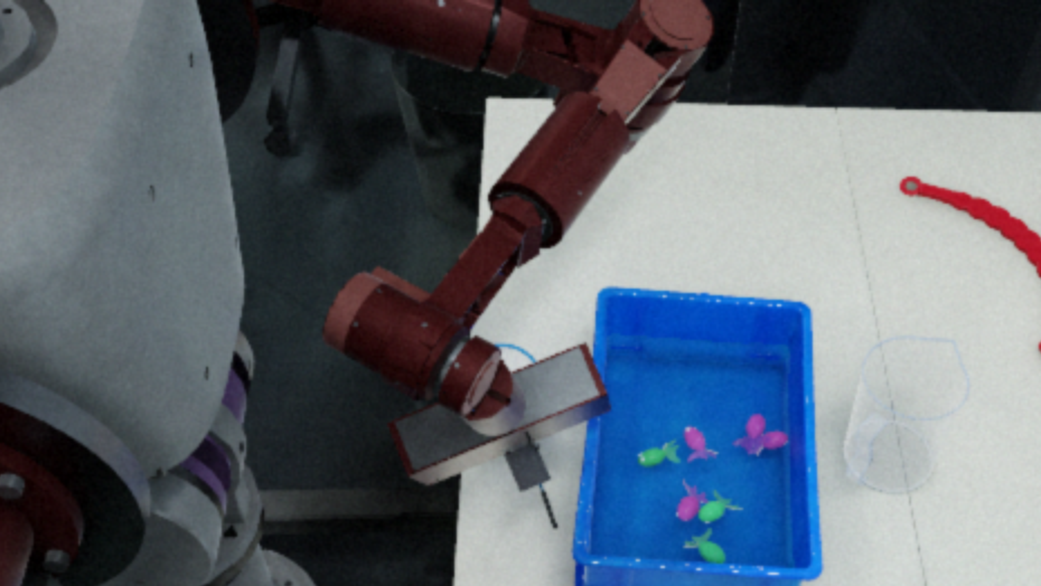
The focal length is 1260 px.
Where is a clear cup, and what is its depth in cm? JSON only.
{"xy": [876, 455], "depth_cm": 110.3}
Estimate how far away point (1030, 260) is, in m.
1.331
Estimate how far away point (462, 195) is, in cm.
221.6
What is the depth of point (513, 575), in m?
1.059
